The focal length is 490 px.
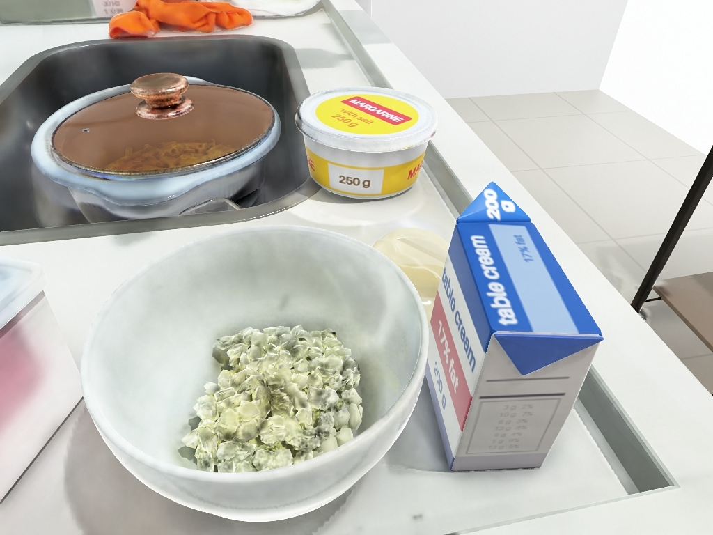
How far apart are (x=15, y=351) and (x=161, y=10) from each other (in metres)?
0.713

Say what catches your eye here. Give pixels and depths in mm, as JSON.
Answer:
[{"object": "orange cloth", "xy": [212, 18], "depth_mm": 743}, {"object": "brown glass lid", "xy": [113, 148], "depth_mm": 509}]

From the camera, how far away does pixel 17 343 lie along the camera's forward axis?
0.623 ft

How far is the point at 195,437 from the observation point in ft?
0.638

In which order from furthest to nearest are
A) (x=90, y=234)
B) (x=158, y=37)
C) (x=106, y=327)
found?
(x=158, y=37), (x=90, y=234), (x=106, y=327)

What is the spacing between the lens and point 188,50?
0.727 metres

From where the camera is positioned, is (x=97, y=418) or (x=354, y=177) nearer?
(x=97, y=418)

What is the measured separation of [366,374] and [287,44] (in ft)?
2.005

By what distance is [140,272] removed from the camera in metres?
0.202

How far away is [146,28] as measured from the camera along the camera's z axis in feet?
2.343

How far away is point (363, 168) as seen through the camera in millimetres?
358

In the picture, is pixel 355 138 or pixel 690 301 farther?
pixel 690 301

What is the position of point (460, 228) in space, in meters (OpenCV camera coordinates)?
(0.042, -0.015, 0.195)

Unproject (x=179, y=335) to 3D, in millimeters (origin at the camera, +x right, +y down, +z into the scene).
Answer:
(-81, 31, 224)

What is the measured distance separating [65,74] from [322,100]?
49.1 centimetres

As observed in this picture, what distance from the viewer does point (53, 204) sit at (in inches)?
23.90

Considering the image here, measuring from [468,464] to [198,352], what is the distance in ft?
0.438

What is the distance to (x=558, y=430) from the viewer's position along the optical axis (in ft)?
0.638
